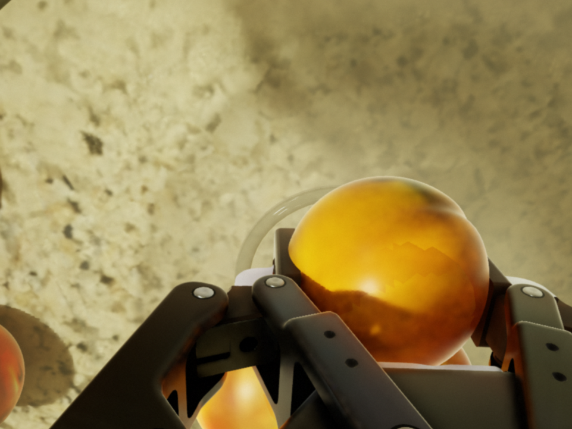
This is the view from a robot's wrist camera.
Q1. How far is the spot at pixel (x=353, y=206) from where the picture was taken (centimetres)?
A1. 12.6

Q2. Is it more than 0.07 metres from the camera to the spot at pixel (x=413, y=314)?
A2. yes

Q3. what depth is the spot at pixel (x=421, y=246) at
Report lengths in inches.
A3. 4.5

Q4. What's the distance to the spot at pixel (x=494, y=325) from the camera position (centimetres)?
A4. 12.8

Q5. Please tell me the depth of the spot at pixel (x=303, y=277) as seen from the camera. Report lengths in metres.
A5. 0.127

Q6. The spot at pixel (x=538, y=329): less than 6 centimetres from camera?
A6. no

